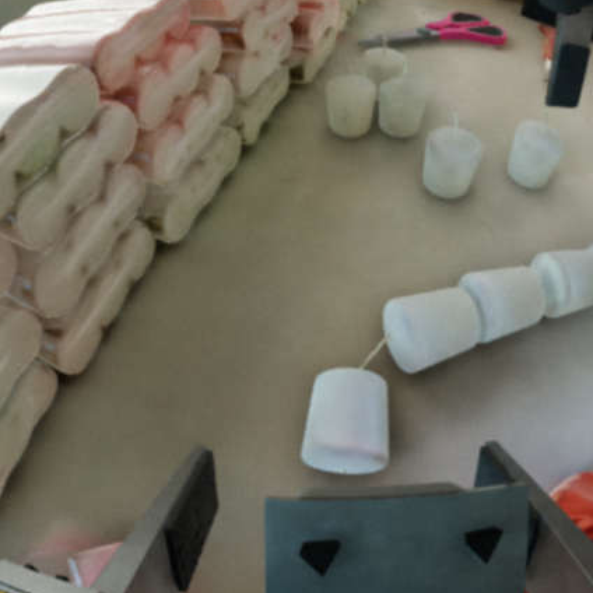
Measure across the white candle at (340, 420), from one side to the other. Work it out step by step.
Physical size ≈ 3.5 cm
Opposite edges: (307, 420), (388, 420)
Size in the image = 388 − 307 = 81 px
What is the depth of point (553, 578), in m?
0.072
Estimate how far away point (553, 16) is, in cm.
50.2
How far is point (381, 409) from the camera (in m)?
0.176
